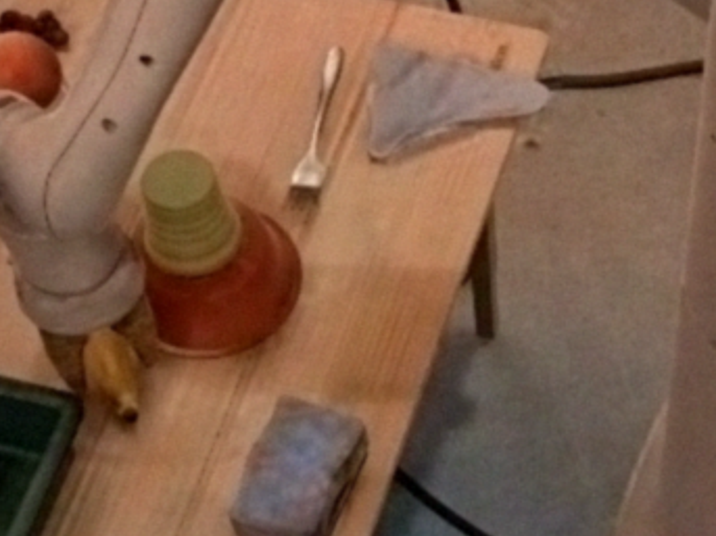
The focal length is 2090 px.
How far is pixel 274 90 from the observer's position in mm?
1921

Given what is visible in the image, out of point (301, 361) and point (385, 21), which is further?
point (385, 21)

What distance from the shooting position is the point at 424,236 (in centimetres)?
181.4

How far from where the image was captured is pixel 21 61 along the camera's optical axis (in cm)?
172.8

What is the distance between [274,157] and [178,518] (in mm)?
364

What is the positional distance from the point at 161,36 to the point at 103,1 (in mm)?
535

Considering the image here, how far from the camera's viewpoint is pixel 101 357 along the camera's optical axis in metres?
1.738

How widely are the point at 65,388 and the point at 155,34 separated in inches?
15.59

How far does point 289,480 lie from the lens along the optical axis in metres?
1.606

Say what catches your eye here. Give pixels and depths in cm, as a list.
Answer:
- green cup (174,236): 169.7 cm
- fork (330,76): 192.1 cm
- grey-blue block (299,445): 162.2 cm
- grey-blue cloth (397,96): 189.3 cm

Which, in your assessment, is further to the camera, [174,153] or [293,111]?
[293,111]

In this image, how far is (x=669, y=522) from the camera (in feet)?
5.770

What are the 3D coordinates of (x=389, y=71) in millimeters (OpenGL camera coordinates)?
(29, 179, -1917)

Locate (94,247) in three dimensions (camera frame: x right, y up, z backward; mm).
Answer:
(-193, 15, -1556)

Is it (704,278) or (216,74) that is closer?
(704,278)

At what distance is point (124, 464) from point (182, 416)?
62mm

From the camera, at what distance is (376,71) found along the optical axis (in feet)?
6.294

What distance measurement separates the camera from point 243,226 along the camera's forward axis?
1755 millimetres
